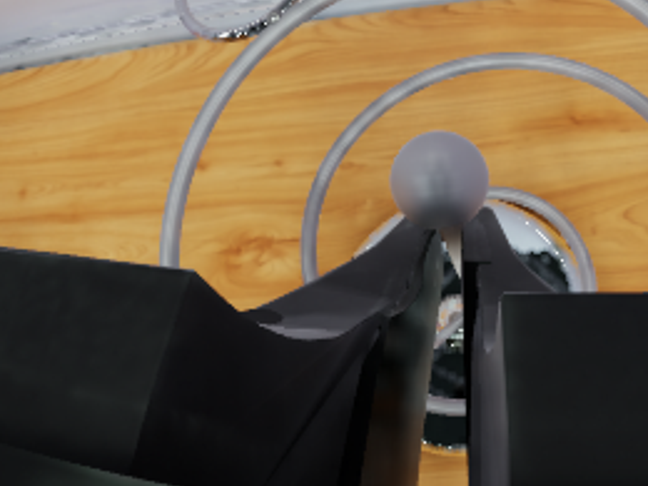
[request] camera to the spot at (499,58) distance pls
[reply] 210 mm
[request] Give me the range from the camera to the spot at (405,18).
[reply] 429 mm
[request] What is the depth value of the spot at (305,118)?
[reply] 437 mm
